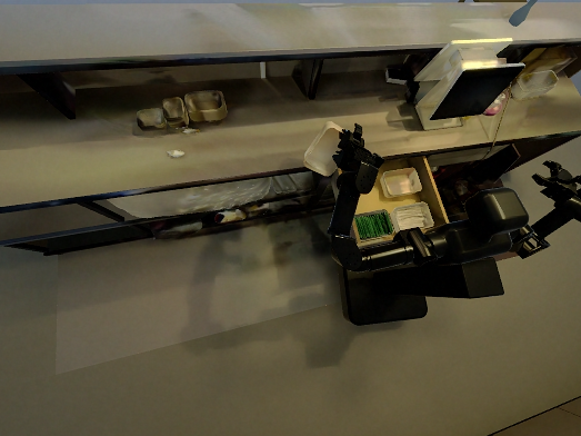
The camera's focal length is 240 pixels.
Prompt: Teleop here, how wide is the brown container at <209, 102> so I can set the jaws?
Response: Roughly 17.7 cm.

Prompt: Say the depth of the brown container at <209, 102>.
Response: Roughly 117.7 cm.

